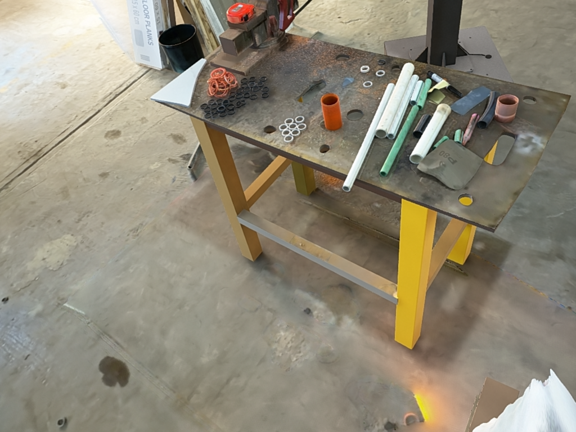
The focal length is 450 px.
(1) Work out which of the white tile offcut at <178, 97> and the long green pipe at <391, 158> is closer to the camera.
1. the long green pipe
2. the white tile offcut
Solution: 1
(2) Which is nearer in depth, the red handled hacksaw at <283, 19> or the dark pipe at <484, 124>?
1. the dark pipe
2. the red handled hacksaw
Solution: 1
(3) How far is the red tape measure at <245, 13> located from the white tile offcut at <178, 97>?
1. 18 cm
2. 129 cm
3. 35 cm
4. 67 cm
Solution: 3
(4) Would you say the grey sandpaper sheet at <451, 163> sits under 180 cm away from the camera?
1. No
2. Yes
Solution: 2
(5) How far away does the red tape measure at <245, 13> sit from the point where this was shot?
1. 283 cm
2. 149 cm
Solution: 2
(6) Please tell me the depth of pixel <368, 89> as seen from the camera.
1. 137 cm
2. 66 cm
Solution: 1
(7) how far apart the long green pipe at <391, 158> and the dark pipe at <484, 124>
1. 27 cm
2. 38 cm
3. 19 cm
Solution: 1
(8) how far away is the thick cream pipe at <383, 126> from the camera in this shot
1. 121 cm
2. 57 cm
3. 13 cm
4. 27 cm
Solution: 1
